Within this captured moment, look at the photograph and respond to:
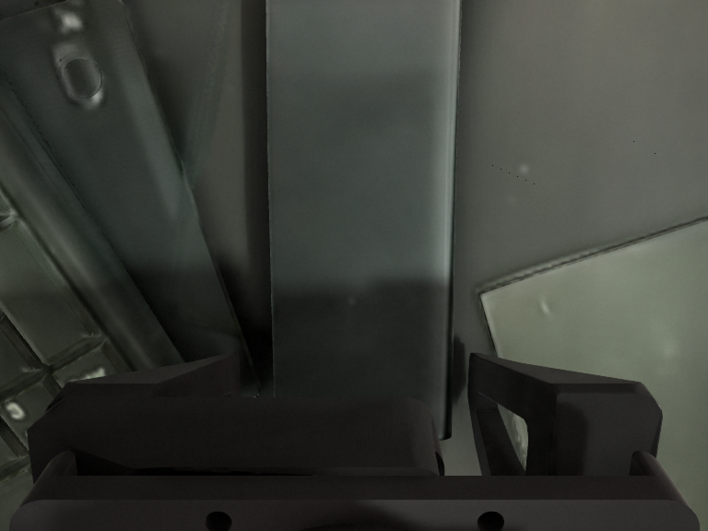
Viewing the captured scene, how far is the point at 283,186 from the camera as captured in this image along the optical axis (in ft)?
0.623

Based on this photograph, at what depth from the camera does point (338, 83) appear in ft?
0.609

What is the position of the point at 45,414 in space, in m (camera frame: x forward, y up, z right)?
(0.125, -0.026, -0.054)

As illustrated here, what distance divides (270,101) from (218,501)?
4.42 inches

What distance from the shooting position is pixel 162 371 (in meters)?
0.157

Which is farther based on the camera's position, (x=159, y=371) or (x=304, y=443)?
(x=159, y=371)

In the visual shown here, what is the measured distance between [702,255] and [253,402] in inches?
5.82

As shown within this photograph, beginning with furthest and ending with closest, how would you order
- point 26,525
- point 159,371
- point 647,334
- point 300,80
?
point 647,334 > point 300,80 > point 159,371 > point 26,525

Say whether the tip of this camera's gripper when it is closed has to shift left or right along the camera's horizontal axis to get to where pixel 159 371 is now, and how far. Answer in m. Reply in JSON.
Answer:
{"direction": "left", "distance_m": 0.042}

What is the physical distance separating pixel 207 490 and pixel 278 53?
0.117m

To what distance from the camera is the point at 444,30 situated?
18.4 cm

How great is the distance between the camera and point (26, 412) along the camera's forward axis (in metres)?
0.195

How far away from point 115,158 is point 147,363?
2.29 inches

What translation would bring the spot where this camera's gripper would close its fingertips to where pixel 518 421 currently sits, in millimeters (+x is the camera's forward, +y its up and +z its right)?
(8, -16, 50)

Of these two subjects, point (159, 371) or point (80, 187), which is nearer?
point (159, 371)

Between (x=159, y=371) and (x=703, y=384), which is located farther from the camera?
(x=703, y=384)

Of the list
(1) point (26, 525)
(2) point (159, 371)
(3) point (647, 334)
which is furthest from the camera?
(3) point (647, 334)

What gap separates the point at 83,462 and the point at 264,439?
0.030 m

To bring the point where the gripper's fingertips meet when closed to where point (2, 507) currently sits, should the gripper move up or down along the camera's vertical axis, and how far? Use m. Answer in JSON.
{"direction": "down", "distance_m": 0.036}

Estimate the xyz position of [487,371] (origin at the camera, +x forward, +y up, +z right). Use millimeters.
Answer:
(183, -27, 34)

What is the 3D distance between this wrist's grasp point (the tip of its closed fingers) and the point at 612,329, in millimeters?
78

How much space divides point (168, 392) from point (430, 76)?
10.3cm

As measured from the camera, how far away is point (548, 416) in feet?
0.446

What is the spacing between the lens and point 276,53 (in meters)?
0.184

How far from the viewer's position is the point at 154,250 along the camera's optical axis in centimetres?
20.6

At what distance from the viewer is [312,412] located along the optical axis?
0.416 ft

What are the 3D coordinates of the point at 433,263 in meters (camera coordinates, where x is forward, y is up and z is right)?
(0.194, 0.001, 0.022)
